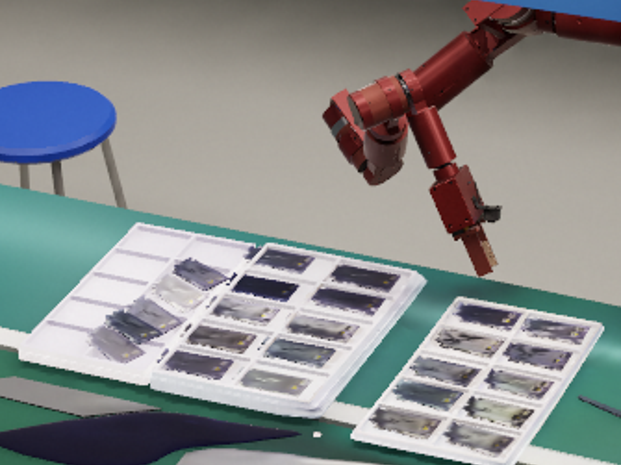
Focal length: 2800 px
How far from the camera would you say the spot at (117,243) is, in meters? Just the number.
4.47
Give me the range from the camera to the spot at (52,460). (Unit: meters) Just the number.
3.98
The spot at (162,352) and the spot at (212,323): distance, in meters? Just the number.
0.11
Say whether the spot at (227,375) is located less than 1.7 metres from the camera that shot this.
No
